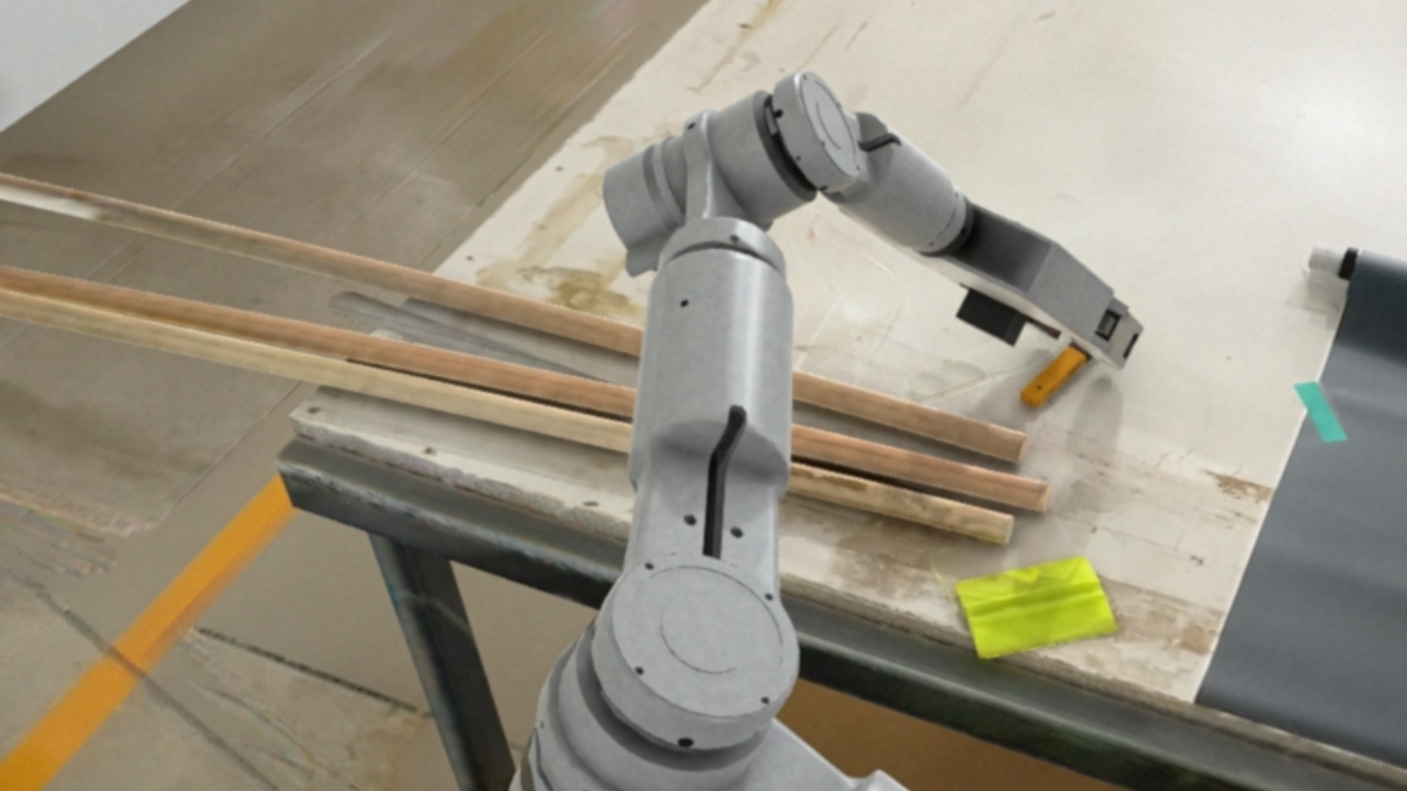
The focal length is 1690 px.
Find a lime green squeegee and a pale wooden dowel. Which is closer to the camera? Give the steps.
Lime green squeegee: pixel (1008, 622), depth ≈ 111.3 cm
Pale wooden dowel: pixel (486, 406), depth ≈ 125.4 cm
Compare the depths: 111.3 < 125.4
Answer: lime green squeegee
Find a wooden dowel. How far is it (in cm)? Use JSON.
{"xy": [471, 372], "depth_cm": 128.5}
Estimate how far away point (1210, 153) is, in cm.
150.4
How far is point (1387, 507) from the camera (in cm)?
118.7
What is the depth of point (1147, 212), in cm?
144.3
